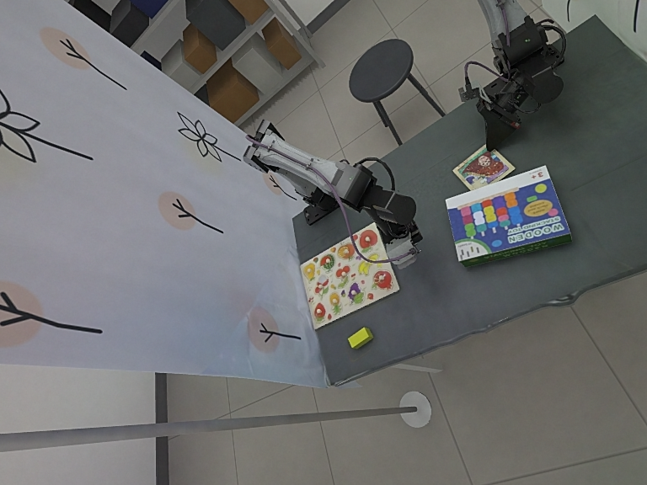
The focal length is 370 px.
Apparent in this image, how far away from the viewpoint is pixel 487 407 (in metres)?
1.42

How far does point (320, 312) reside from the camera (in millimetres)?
1093

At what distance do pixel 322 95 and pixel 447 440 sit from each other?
85.62 inches

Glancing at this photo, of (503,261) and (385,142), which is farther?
(385,142)

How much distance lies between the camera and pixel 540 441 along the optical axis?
1.30 meters

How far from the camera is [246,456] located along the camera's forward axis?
6.540 feet

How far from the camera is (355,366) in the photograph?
0.98m

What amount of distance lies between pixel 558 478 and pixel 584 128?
1138 mm

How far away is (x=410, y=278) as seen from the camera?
971 mm

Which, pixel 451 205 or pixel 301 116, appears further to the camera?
pixel 301 116

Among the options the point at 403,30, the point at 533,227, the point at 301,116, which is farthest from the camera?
the point at 301,116

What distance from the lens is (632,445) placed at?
116.6 cm

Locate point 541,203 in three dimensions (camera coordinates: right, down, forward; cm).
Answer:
(46.3, -8.3, 79.0)

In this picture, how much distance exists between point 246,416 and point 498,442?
1311 mm

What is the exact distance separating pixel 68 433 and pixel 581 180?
105.9cm

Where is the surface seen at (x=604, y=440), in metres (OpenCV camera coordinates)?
(0.912, 0.644, 1.206)

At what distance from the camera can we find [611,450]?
3.901 ft
